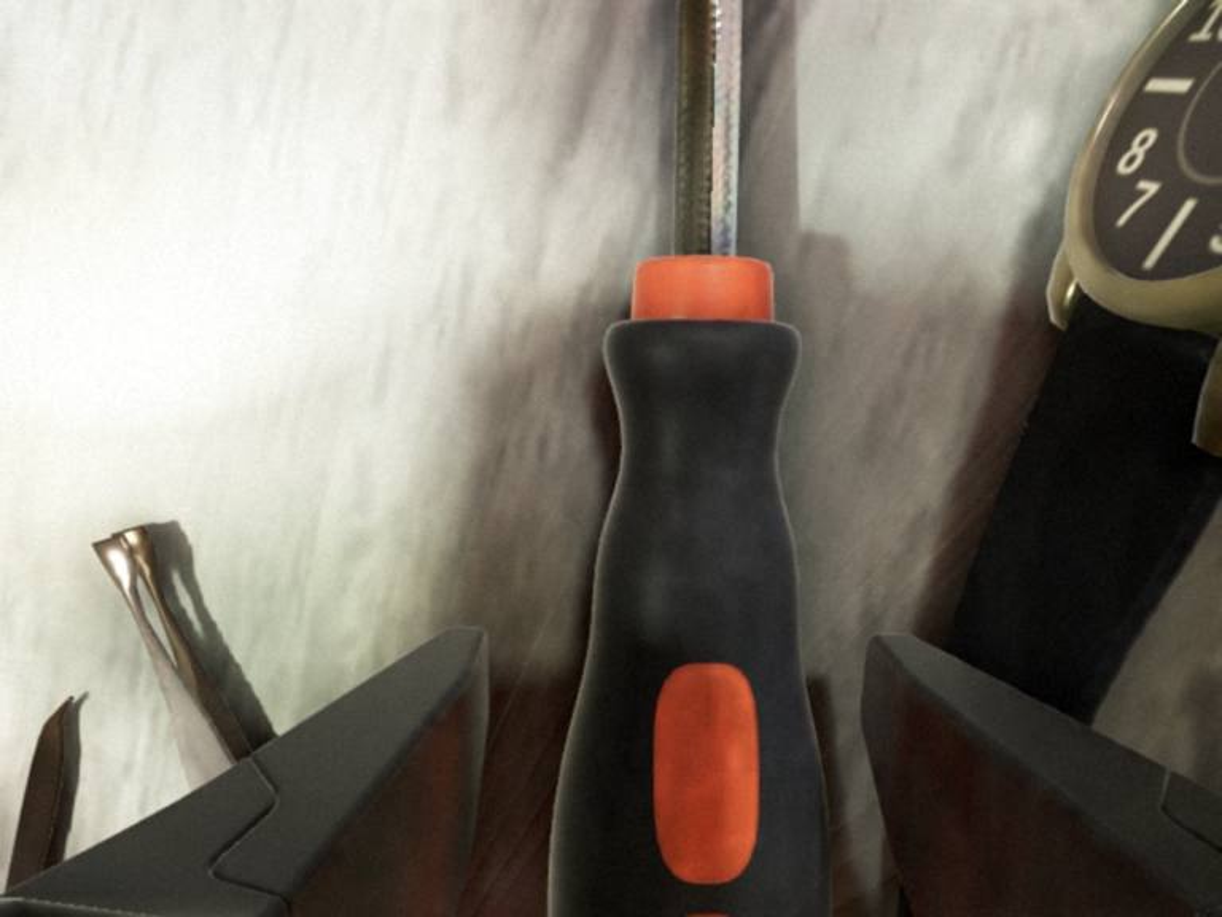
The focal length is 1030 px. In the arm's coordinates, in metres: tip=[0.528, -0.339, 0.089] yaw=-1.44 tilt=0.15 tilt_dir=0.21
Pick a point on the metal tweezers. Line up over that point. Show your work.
Metal tweezers: at (196, 731)
Going straight down, the gripper lands at: (668, 629)
Gap right in the image ≈ -0.055 m
Gap up in the image ≈ -0.011 m
Image right, in the arm's axes = (cos(yaw), sin(yaw)) = (cos(-1.44), sin(-1.44)) = (0.130, -0.991)
Image up, in the arm's axes = (-sin(yaw), cos(yaw)) = (0.991, 0.130)
Move = gap right × image right + gap up × image up = -0.055 × (0.130, -0.991) + (-0.011) × (0.991, 0.130) = (-0.018, 0.053) m
New position = tip + move = (0.528, -0.339) + (-0.018, 0.053) = (0.510, -0.286) m
Distance to move = √((-0.018)² + 0.053²) = 0.056 m
Lined up to begin with (within 0.02 m)? 0.056 ≥ 0.02, so no
